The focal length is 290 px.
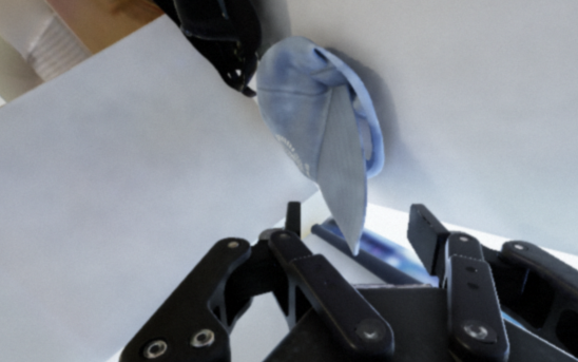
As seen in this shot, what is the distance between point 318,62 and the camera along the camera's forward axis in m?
0.228

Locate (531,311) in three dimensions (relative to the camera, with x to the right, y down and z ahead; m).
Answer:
(0.092, 0.050, 0.105)

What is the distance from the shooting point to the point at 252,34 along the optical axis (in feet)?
0.909

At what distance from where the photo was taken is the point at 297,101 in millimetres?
273

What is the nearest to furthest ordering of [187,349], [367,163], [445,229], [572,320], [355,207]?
[187,349] → [572,320] → [445,229] → [355,207] → [367,163]

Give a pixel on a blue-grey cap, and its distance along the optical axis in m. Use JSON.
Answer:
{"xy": [333, 101], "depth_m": 0.249}

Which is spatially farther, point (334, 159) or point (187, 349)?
point (334, 159)

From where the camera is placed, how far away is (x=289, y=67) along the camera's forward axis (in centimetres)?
26.0

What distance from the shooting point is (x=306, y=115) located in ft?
0.884

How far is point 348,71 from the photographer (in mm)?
200

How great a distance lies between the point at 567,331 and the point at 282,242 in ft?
0.329

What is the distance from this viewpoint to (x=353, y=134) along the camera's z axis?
0.226 meters

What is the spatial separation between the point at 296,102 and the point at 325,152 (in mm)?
56

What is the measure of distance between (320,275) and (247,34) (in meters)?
0.254

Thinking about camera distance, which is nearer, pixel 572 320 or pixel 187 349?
pixel 187 349

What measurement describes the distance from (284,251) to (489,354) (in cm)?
6.5

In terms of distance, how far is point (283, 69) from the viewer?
0.263m

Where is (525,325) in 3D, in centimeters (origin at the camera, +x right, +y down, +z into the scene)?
(8.7, 5.3, 10.1)
